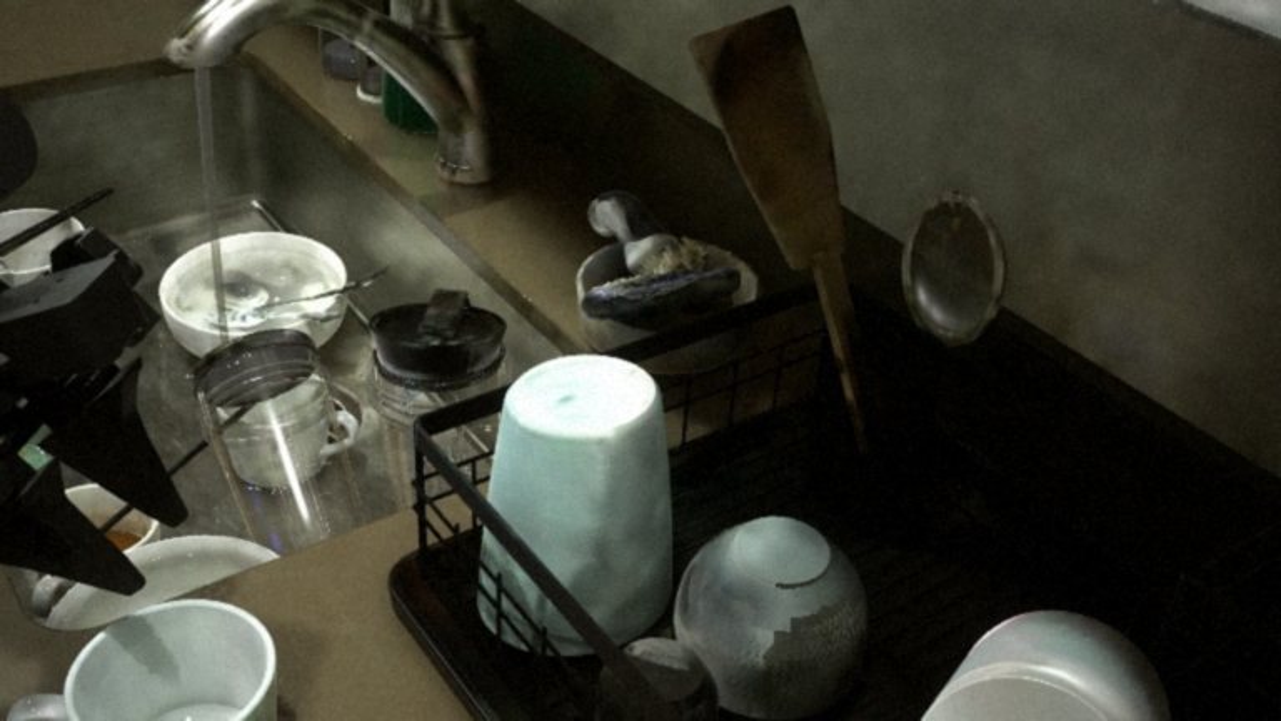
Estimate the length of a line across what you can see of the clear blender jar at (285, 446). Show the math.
True span ≈ 8.8 cm
Edge pixels: (223, 470), (340, 425)
Span in the image = √((340 − 223)² + (470 − 425)²) = 125 px
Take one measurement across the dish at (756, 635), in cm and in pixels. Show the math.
True span ≈ 10.0 cm
Edge pixels: (715, 537), (835, 703)
Span in the image = √((835 − 715)² + (703 − 537)²) = 205 px
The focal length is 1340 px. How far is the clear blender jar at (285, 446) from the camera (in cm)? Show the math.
Distance = focal length × true span ÷ span in the image = 1340 × 8.8 ÷ 125 = 94.3 cm
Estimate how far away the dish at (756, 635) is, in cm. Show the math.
Distance = focal length × true span ÷ span in the image = 1340 × 10.0 ÷ 205 = 65.4 cm
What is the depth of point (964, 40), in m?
0.801
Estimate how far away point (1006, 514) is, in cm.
81.8
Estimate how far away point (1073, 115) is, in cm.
75.2
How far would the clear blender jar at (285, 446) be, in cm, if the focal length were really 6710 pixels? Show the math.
Distance = focal length × true span ÷ span in the image = 6710 × 8.8 ÷ 125 = 472.4 cm
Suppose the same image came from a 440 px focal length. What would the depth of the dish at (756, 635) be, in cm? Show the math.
Distance = focal length × true span ÷ span in the image = 440 × 10.0 ÷ 205 = 21.5 cm
